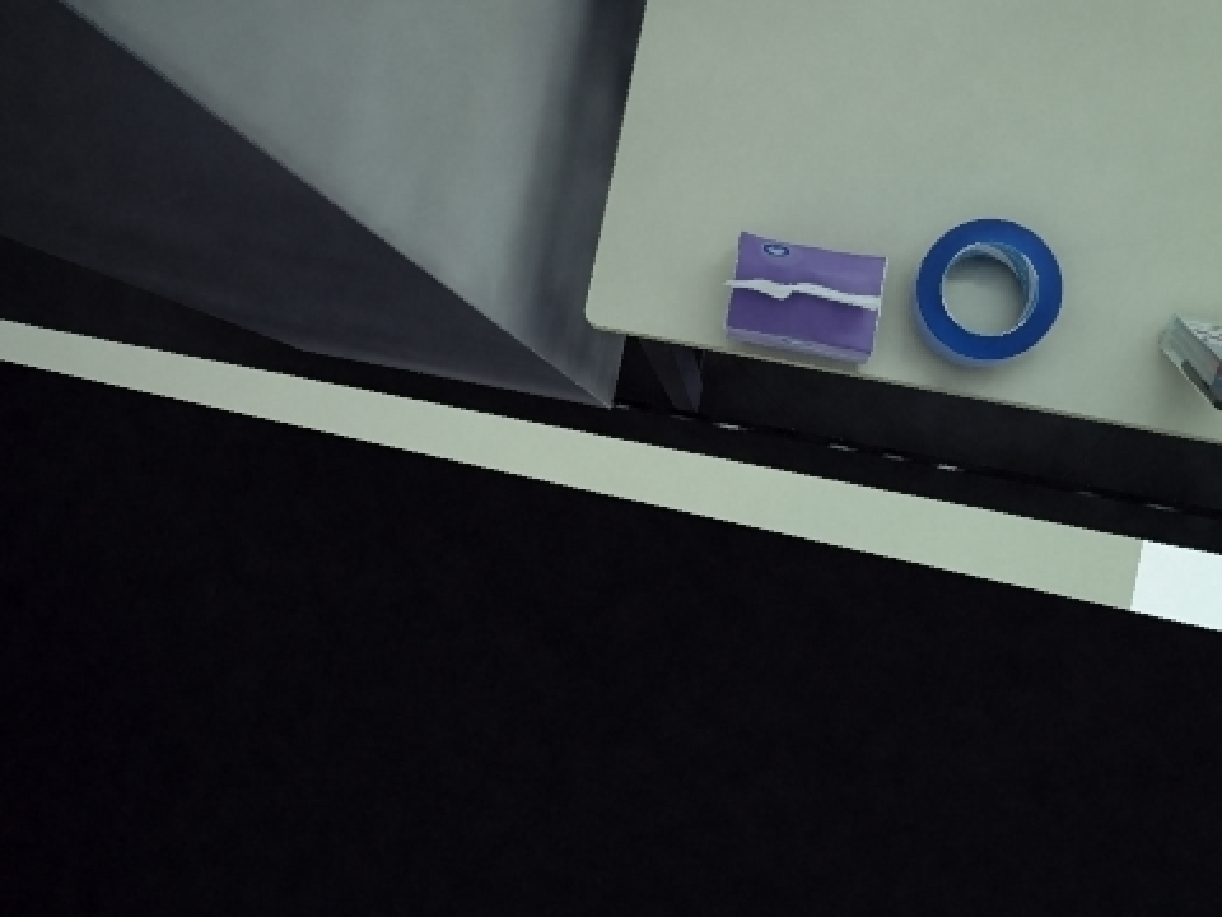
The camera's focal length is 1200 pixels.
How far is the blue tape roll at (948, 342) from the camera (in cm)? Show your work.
Real size ≈ 12.5 cm
Edge pixels: (931, 347), (1040, 238)
Size in pixels = sqrt((1040 - 931)^2 + (347 - 238)^2) = 154 px
Distance = focal length * real size / size in pixels = 1200 * 12.5 / 154 = 97.4 cm
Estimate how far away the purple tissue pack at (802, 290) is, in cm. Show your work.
Real size ≈ 9.2 cm
Edge pixels: (792, 351), (811, 247)
Size in pixels = sqrt((811 - 792)^2 + (351 - 247)^2) = 106 px
Distance = focal length * real size / size in pixels = 1200 * 9.2 / 106 = 104.2 cm
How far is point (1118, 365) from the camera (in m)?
1.03
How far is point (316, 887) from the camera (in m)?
1.85
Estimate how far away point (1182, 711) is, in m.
1.75
